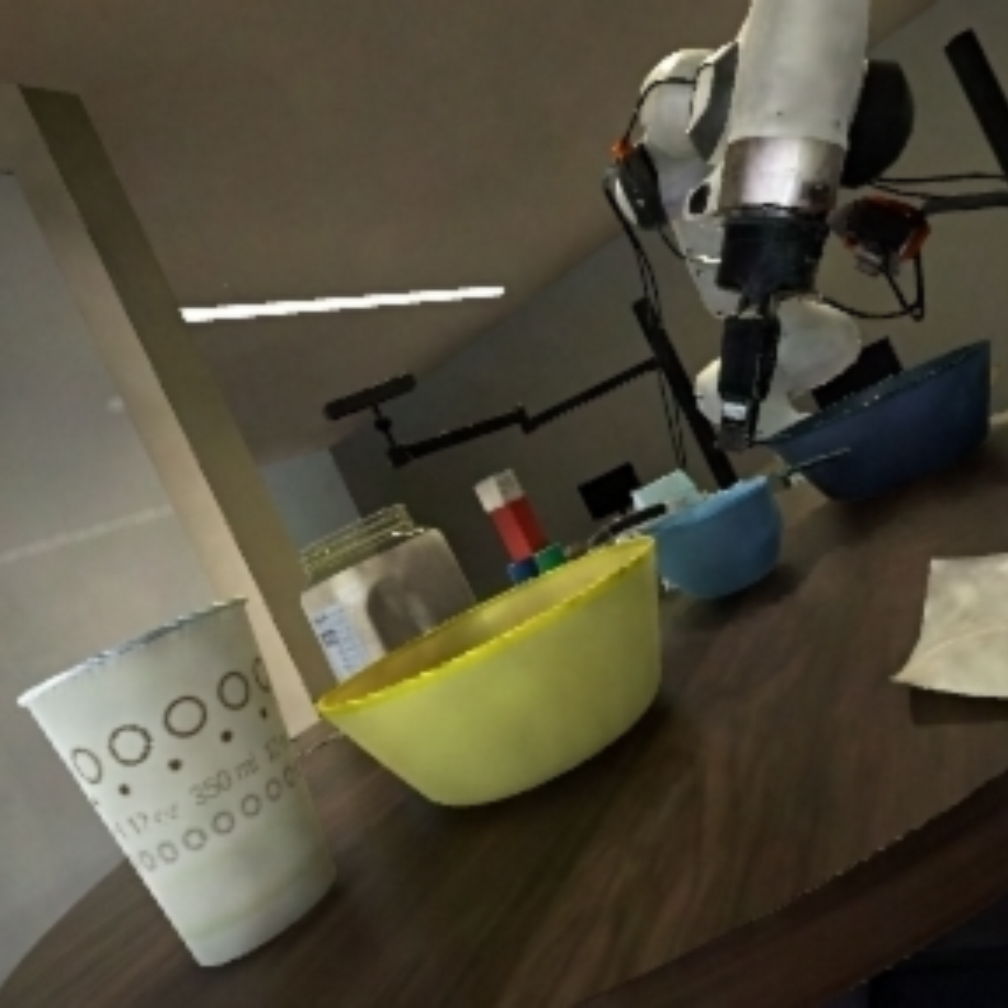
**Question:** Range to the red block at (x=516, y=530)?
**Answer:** 75.6 centimetres

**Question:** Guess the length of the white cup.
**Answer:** 12.4 centimetres

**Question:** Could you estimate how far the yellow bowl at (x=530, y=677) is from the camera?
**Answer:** 27.9 centimetres

